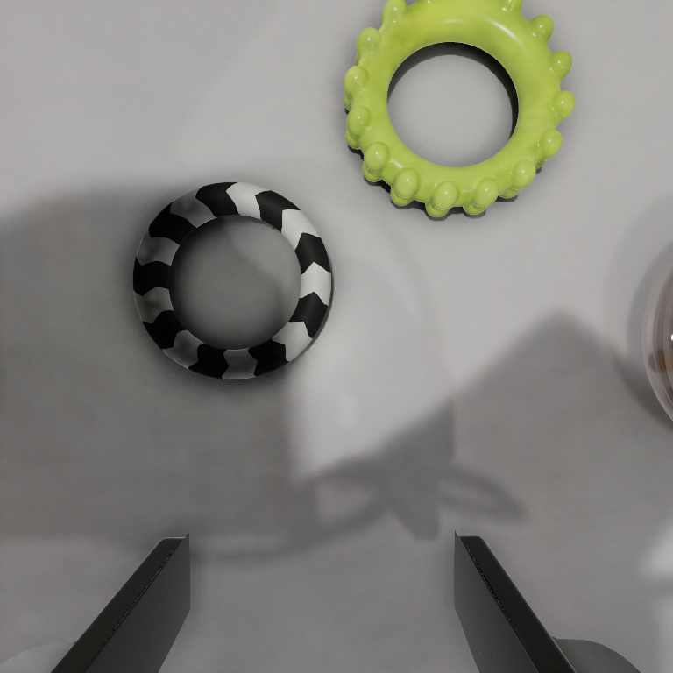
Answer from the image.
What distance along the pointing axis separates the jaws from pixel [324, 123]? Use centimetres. about 1cm
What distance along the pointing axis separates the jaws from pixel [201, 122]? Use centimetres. about 1cm
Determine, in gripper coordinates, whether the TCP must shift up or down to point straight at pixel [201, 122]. up
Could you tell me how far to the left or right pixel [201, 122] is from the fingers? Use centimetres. left 4cm
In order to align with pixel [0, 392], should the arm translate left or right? left
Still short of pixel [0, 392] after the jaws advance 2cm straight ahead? no
